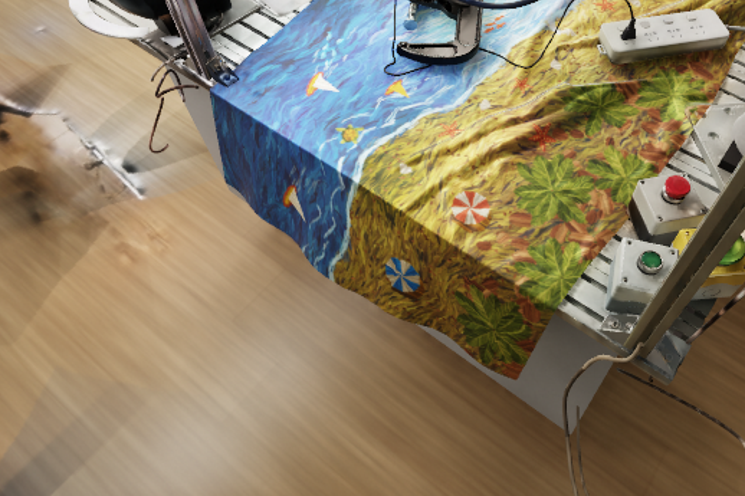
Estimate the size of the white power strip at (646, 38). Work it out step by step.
True size ≈ 22.6 cm
Edge pixels: (596, 46), (728, 27)
Size in the image = √((728 − 596)² + (46 − 27)²) = 133 px
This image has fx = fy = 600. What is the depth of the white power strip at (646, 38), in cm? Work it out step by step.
Depth = focal length × true size / size in the image = 600 × 22.6 / 133 = 102.0 cm
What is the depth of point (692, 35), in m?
1.015
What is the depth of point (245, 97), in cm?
96.5
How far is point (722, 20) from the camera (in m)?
1.069
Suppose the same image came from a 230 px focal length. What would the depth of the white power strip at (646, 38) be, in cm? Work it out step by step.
Depth = focal length × true size / size in the image = 230 × 22.6 / 133 = 39.1 cm
